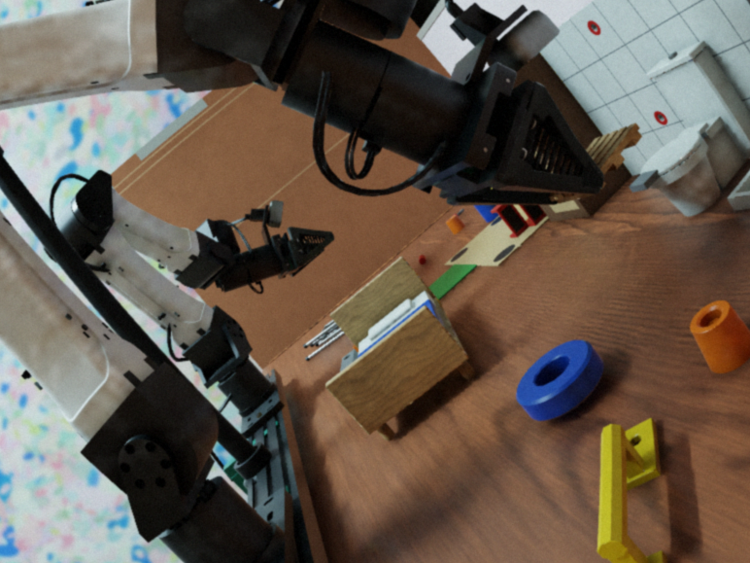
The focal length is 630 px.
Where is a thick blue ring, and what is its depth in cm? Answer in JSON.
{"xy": [554, 398], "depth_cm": 35.9}
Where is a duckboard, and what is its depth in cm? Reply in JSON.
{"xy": [600, 150], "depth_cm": 41.6}
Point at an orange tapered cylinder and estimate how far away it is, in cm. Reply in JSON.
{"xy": [722, 353], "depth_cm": 28.4}
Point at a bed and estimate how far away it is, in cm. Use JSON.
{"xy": [378, 387], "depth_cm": 52.6}
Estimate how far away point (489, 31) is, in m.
0.419
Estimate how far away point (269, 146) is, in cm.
148.4
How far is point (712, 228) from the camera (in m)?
0.435
